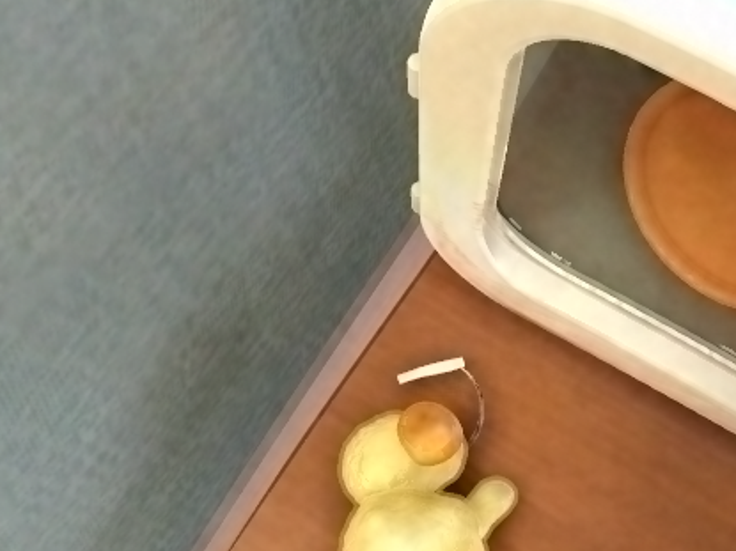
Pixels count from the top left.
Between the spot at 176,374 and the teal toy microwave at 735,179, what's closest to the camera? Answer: the teal toy microwave at 735,179
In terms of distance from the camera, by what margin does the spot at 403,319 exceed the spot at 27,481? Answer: about 51 mm
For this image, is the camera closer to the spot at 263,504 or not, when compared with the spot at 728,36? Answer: no
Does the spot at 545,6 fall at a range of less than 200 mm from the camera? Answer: yes
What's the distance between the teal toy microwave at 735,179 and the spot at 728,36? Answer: about 44 mm
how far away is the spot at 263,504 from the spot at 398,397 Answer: about 51 mm
